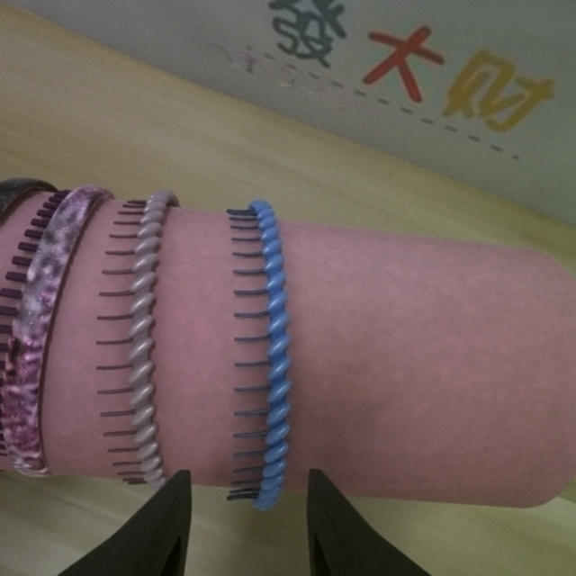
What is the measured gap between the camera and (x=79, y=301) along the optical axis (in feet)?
0.455

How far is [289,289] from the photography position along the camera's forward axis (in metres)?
0.147

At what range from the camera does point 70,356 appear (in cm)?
13.6

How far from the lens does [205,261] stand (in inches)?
5.89

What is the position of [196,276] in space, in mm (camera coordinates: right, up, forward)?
(-30, 4, 146)

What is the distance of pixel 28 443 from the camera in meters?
0.139

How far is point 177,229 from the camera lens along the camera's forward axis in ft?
0.522

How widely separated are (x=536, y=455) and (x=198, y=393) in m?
0.116

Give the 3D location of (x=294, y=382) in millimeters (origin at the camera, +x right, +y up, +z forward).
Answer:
(2, -30, 141)

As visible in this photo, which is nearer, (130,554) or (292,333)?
(130,554)

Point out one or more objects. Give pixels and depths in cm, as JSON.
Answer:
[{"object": "blue headband", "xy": [277, 399], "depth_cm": 13.4}, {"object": "silver comb headband", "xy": [145, 429], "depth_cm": 13.8}, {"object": "mottled pink headband", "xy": [61, 230], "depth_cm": 14.3}]

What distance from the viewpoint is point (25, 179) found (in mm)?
168

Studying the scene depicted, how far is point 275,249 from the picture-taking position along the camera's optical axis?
5.89 inches

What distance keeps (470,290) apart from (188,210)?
0.111 meters

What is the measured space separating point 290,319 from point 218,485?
0.074 metres

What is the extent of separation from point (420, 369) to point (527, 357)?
37 millimetres

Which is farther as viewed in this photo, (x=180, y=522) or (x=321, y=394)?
(x=321, y=394)
